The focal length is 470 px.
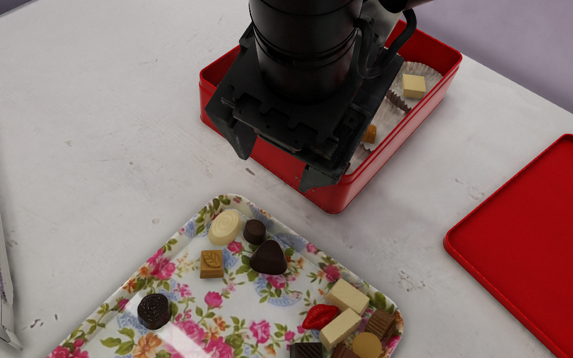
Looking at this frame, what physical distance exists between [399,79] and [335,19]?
41.6 cm

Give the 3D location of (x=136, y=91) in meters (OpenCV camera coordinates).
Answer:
(-0.176, -0.103, 0.555)

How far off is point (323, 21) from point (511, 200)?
0.394 meters

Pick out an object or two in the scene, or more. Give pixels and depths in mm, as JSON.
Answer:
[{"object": "small tan chocolate", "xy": [210, 259], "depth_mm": 418}, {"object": "dark chocolate", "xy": [262, 262], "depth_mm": 424}, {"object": "cream chocolate", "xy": [339, 299], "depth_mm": 413}, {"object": "brown chocolate", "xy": [378, 319], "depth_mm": 399}]

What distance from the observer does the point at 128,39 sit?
1.983 ft

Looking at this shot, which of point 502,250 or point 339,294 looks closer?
point 339,294

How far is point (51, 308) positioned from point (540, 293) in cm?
44.5

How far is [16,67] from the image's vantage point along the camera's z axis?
1.829 feet

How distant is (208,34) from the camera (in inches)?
24.61

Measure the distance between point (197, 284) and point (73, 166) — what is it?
7.33 inches

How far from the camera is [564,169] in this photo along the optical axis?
548 mm

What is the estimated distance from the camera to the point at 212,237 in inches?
17.39

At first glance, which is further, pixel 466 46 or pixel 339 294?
pixel 466 46

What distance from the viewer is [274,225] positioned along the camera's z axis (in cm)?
45.5

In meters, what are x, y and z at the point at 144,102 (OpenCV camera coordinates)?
(-0.163, -0.088, 0.546)

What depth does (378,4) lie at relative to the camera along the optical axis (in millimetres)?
305

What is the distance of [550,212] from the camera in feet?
1.678
